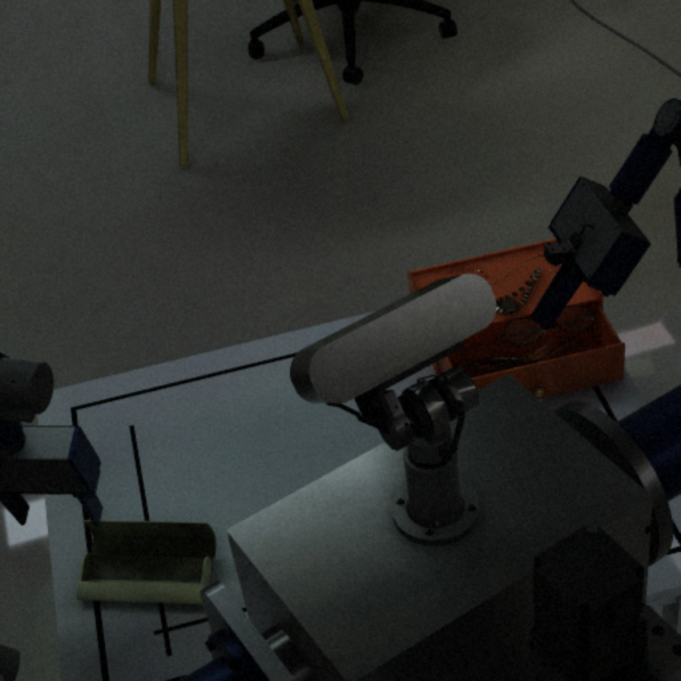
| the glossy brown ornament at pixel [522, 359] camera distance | 1.86 m |
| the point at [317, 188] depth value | 3.63 m |
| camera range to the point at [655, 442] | 1.14 m |
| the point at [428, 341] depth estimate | 0.95 m |
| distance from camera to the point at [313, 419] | 1.85 m |
